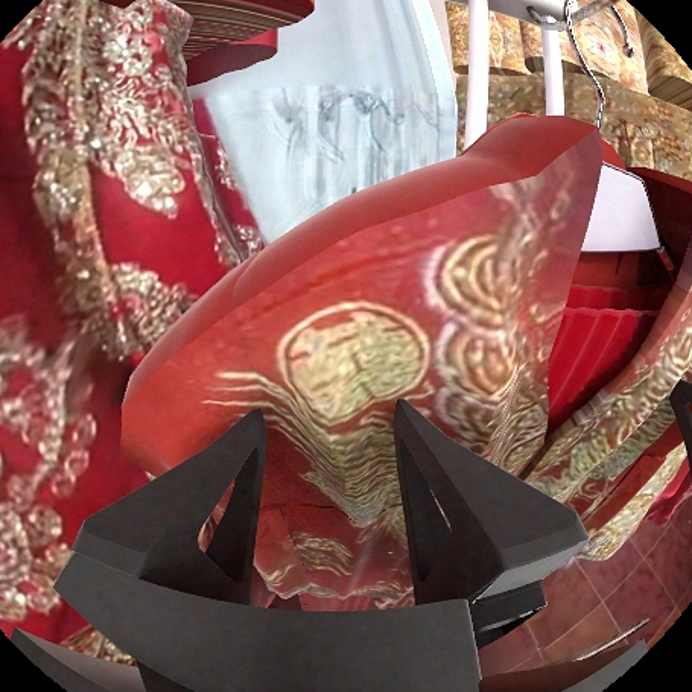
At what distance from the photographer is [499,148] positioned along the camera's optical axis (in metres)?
0.074

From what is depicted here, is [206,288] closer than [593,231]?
No

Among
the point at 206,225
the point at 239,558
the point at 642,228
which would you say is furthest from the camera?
the point at 206,225

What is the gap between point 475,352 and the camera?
0.087 m

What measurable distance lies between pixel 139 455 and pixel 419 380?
0.374 feet

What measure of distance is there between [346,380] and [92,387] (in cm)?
9.8

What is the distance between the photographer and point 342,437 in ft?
0.341

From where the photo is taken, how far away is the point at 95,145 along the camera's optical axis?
0.283 feet

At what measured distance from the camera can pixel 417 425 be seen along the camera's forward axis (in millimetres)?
83

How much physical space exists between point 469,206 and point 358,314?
4.2 cm

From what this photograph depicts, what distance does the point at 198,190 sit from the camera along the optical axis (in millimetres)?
147

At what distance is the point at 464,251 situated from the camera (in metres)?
0.073

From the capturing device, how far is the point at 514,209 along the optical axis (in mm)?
63

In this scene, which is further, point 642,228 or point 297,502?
point 297,502

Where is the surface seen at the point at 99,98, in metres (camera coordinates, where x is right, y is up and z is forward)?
(-0.123, 0.124, 0.081)

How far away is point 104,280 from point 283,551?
0.242m

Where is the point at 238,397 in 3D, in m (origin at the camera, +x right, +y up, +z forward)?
(-0.035, -0.017, 0.096)
